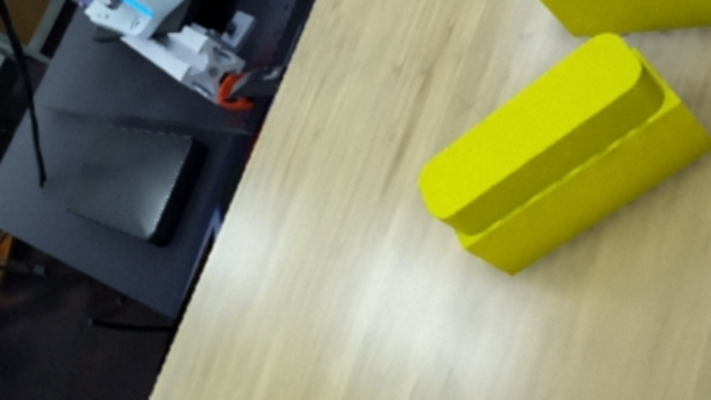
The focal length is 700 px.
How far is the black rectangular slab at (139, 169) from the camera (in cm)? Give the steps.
Actual span ≈ 9.6 cm
Edge pixels: (114, 230), (155, 132)
Span in pixels = √((155 − 114)² + (230 − 132)²) = 106 px
Depth = focal length × actual span ÷ span in pixels = 700 × 9.6 ÷ 106 = 63.4 cm
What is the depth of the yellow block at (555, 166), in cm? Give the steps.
Actual span ≈ 9.5 cm
Edge pixels: (458, 240), (666, 82)
Span in pixels = √((666 − 458)² + (240 − 82)²) = 261 px
Depth = focal length × actual span ÷ span in pixels = 700 × 9.5 ÷ 261 = 25.5 cm
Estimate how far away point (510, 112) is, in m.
0.262
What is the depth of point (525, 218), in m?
0.271
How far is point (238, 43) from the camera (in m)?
0.617
